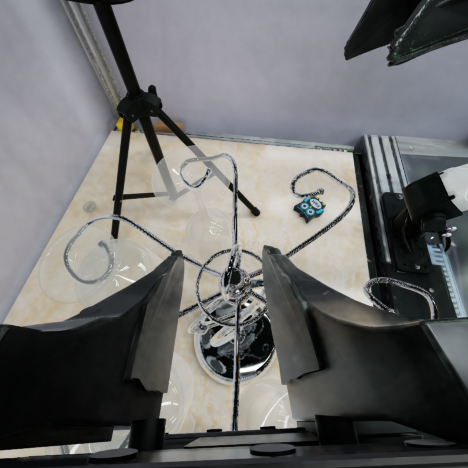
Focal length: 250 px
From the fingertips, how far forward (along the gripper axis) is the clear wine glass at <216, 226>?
97 millimetres
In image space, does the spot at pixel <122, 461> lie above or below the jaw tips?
below
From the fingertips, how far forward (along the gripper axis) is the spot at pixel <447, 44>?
112 millimetres
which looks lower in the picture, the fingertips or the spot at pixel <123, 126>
the fingertips
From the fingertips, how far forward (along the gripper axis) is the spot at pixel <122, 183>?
248 millimetres
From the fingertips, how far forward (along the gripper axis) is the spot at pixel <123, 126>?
282 millimetres
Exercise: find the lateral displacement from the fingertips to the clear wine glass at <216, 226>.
16 millimetres to the left
